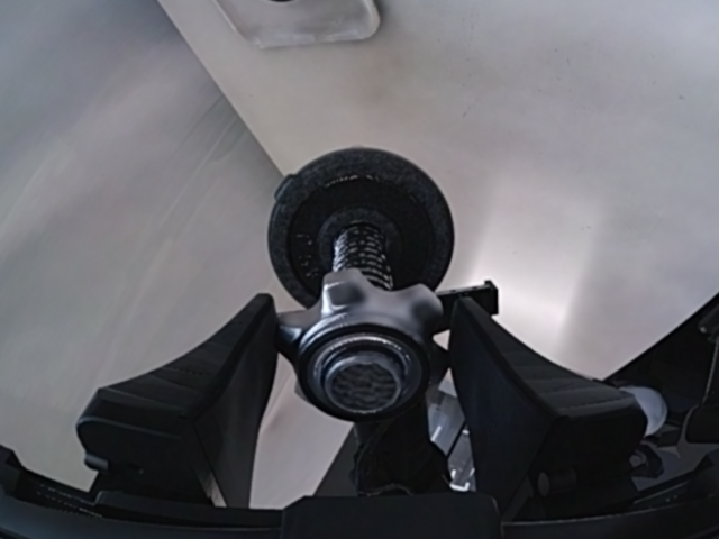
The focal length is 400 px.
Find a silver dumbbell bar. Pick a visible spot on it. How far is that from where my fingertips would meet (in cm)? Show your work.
Where the fingertips would meet: pixel (364, 321), depth ≈ 12.5 cm
Silver dumbbell bar: pixel (363, 377), depth ≈ 10.3 cm
Ahead = object depth - fingertip depth = 10.3 - 12.5 = -2.2 cm
Right of the fingertips ≈ -0.1 cm
Down from the fingertips ≈ 1.0 cm
Distance = sqrt(ahead^2 + right^2 + down^2) = sqrt((-2.2)^2 + (-0.1)^2 + 1.0^2) = 2.4 cm
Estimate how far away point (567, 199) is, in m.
0.401
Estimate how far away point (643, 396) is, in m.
0.806
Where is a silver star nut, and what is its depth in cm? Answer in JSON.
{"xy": [391, 319], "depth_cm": 10.4}
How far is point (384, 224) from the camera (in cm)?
18.8
